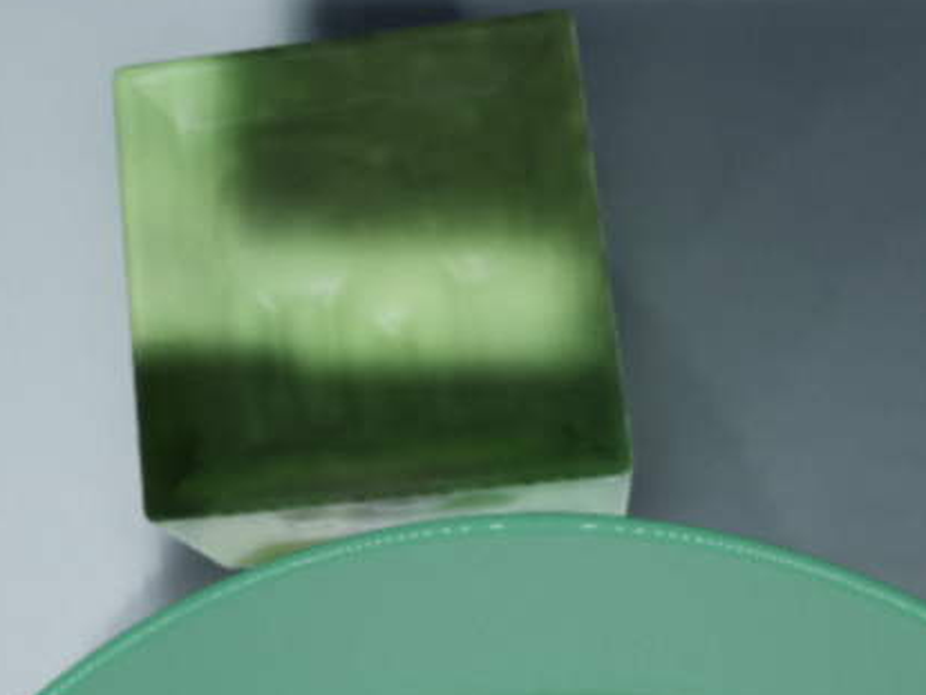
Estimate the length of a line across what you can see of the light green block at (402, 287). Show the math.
Real size: about 5.4 cm
Edge pixels: (129, 324), (605, 260)
Apparent size = sqrt((605 - 129)^2 + (324 - 260)^2) = 480 px
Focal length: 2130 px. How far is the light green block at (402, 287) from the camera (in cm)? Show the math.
Distance from the camera = focal length * real size / apparent size = 2130 * 5.4 / 480 = 24.0 cm
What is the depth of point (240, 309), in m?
0.242
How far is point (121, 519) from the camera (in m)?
0.290
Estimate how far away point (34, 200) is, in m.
0.304
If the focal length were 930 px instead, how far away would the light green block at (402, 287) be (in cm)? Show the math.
Distance from the camera = focal length * real size / apparent size = 930 * 5.4 / 480 = 10.5 cm
